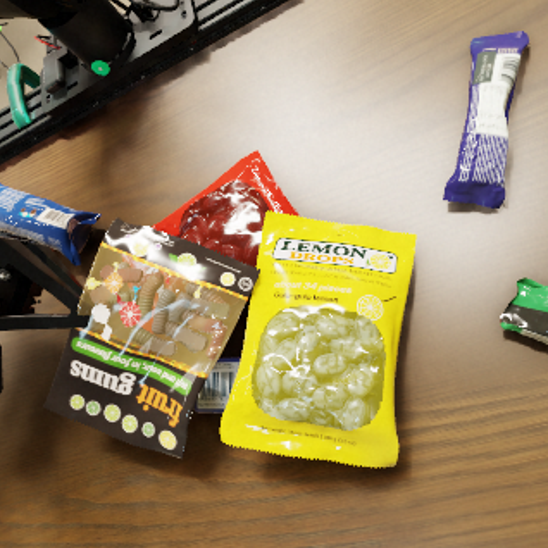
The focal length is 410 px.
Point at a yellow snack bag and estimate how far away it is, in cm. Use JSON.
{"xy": [302, 376], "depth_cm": 25.0}
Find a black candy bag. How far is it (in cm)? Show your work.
Pixel: (147, 335)
Opposite edges: (106, 434), (187, 241)
Apparent span = √((187 − 106)² + (434 − 241)²) = 209 px
Physical span ≈ 15.2 cm
Distance = focal length × physical span ÷ apparent span = 410 × 15.2 ÷ 209 = 29.8 cm
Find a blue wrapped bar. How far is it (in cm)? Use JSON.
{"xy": [52, 216], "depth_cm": 38.0}
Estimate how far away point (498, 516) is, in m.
0.237
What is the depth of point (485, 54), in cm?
29.5
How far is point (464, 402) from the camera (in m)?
0.258
